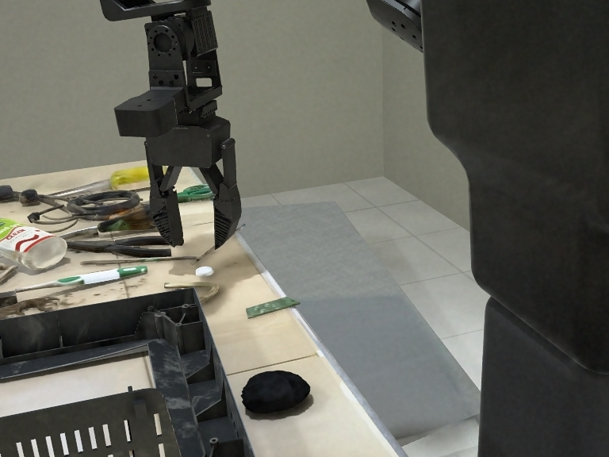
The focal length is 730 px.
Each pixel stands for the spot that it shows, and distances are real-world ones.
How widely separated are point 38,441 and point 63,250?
565 millimetres

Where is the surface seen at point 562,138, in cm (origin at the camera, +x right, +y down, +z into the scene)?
(19.7, -6.9, 55.9)

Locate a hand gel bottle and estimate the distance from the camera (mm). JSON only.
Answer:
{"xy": [24, 251], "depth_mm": 903}

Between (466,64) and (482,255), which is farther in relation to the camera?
(482,255)

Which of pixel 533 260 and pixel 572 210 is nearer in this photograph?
pixel 572 210

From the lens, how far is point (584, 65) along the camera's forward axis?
0.515 m

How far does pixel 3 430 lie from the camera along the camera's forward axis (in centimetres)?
38.7

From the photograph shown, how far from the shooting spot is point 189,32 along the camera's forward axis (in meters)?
0.760

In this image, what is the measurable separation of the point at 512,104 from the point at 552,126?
0.054 metres

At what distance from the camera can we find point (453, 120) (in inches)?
28.16

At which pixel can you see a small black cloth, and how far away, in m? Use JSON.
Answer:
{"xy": [280, 388], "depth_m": 0.614}

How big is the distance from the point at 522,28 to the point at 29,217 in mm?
756

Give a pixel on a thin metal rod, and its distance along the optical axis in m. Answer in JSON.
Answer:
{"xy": [187, 258], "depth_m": 0.925}

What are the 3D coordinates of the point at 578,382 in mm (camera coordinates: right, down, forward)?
(251, 141, 671)

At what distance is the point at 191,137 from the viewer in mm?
795

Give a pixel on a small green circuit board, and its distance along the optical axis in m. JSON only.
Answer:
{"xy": [263, 307], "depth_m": 0.792}

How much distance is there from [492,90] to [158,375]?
15.39 inches

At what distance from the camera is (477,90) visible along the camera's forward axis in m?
0.659

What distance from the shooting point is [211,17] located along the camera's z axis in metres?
0.812

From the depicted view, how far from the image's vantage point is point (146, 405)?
0.406 meters
